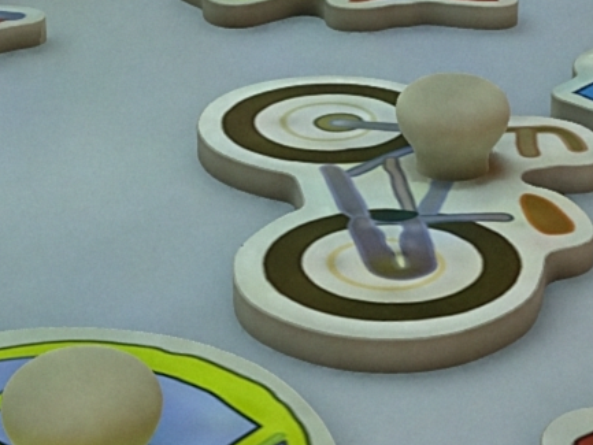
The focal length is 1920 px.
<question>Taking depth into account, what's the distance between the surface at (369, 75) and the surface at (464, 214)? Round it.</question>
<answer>Best guess: 5 centimetres.</answer>
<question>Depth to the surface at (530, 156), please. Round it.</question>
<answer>21 centimetres or so.</answer>
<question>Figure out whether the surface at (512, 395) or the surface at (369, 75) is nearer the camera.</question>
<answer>the surface at (512, 395)</answer>
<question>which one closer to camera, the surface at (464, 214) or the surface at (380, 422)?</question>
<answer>The closer one is the surface at (380, 422).</answer>
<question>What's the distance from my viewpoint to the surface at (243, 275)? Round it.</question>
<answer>About 19 centimetres.</answer>
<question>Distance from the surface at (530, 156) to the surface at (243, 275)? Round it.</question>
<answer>I get 4 centimetres.</answer>
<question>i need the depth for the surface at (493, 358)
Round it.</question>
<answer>That's 18 centimetres.</answer>
